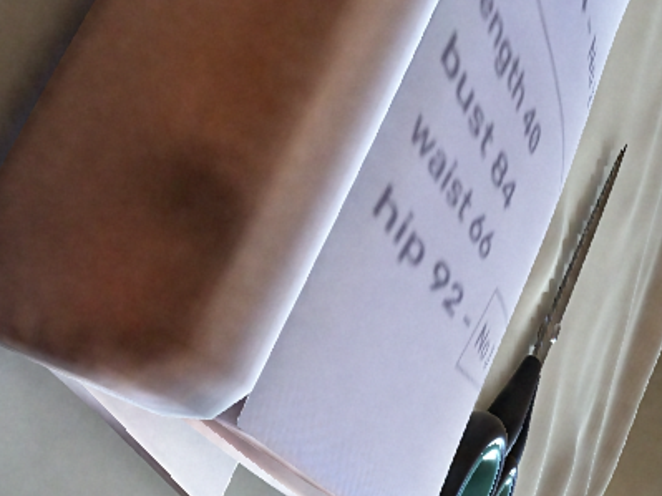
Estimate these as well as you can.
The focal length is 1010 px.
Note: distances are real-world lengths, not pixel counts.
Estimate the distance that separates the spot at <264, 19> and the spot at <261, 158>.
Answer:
15 millimeters
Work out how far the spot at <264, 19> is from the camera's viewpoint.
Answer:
104 millimeters
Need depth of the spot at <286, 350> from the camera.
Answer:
125 millimeters
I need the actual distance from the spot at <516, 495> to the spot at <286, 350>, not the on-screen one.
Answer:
332 millimeters
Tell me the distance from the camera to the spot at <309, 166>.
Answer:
104 millimeters
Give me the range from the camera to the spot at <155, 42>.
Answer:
103 millimeters
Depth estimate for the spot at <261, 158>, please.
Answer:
101 millimeters
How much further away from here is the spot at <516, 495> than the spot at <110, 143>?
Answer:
332 millimeters
